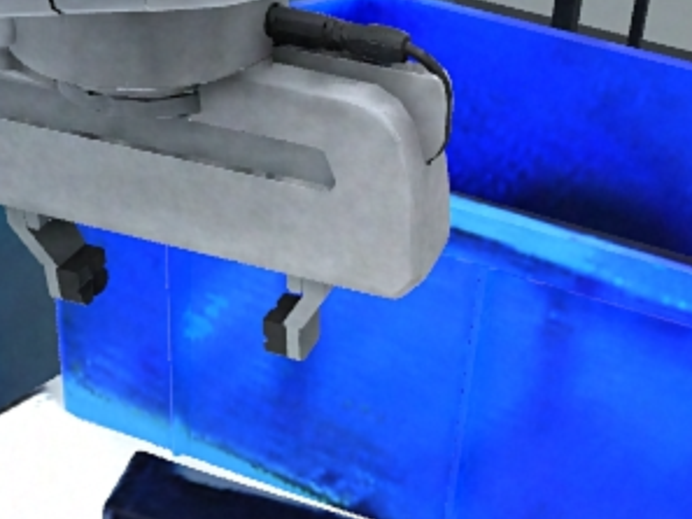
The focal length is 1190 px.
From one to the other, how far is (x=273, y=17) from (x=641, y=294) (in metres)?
0.217

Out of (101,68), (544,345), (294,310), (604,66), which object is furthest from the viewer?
(604,66)

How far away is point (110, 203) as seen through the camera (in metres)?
0.429

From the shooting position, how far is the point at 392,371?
1.945 feet

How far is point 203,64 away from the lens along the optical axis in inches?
14.47

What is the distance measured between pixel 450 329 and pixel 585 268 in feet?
0.274

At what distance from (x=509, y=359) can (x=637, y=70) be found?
0.328 m

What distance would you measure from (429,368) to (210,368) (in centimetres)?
12.5

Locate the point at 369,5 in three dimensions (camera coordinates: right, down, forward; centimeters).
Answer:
(1.7, -18.6, 87.8)

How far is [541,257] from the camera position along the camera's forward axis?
20.50 inches

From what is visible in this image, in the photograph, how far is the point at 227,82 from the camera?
1.249 feet

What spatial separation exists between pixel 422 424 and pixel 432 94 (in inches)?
10.41

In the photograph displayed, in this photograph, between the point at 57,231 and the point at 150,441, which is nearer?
the point at 57,231

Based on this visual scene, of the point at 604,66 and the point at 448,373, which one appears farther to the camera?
the point at 604,66

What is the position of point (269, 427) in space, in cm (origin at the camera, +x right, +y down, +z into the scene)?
(-3.9, 8.7, 64.0)

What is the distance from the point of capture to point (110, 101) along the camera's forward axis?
38.7cm

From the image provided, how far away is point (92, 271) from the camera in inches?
18.93

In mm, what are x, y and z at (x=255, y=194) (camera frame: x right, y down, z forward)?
(-29, -21, 401)

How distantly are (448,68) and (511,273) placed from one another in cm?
37.0

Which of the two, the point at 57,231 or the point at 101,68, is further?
the point at 57,231

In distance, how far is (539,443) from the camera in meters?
0.569

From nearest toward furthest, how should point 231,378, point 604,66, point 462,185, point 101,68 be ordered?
point 101,68, point 231,378, point 604,66, point 462,185

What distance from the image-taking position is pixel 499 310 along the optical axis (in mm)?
554
